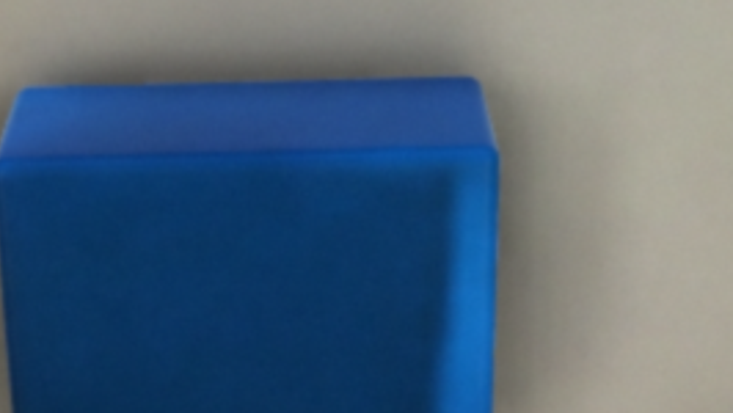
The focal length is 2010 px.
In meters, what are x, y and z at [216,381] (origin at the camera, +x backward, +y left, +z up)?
(-0.142, 0.011, -0.012)

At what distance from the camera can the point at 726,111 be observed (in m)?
0.154

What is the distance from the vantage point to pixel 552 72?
0.498ft

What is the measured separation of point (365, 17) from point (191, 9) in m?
0.013

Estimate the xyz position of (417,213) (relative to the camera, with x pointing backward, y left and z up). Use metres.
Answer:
(-0.138, -0.003, 0.000)

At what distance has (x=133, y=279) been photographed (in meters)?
0.139

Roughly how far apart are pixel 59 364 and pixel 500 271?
3.7 centimetres

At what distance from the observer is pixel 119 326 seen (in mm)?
140

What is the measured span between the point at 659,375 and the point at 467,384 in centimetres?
2.5

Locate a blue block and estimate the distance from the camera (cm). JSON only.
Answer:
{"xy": [254, 240], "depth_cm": 13.8}

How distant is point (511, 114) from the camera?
15.3 cm

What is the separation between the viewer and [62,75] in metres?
0.150

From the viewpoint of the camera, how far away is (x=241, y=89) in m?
0.148

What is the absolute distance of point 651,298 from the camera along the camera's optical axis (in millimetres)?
159
